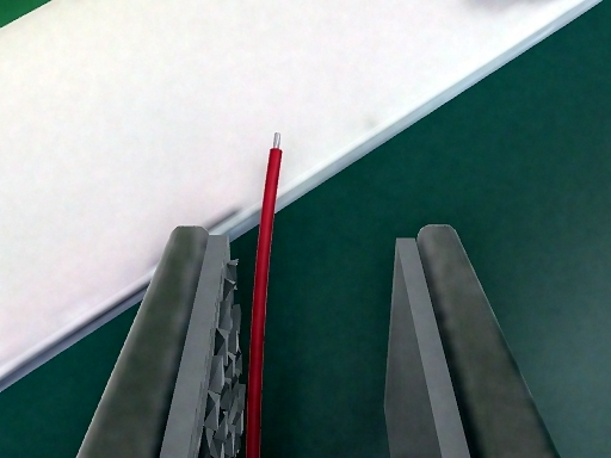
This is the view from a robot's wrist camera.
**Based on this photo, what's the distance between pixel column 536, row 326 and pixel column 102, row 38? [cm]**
7.9 cm

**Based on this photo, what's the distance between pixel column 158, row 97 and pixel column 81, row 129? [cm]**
1.2 cm

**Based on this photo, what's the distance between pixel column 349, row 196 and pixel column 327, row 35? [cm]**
2.6 cm

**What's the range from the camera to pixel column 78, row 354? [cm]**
10.2 cm

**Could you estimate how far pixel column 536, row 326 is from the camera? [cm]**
10.5 cm

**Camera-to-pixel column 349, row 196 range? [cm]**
11.1 cm

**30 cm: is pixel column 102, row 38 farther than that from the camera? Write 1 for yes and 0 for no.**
0

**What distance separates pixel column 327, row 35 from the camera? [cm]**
11.4 cm

